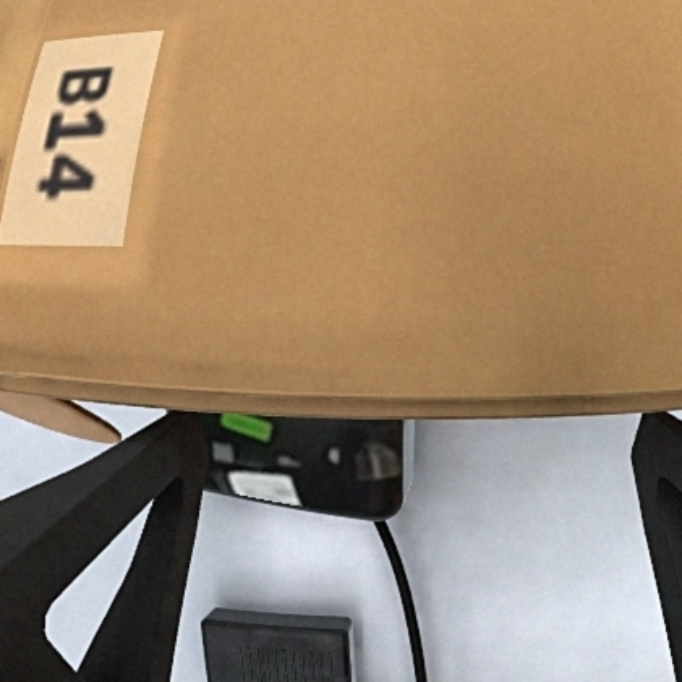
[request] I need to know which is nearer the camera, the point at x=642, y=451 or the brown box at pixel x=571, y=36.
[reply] the brown box at pixel x=571, y=36
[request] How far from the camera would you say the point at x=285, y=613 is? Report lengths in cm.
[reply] ~28.0 cm
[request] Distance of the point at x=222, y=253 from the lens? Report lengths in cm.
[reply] ~8.9 cm
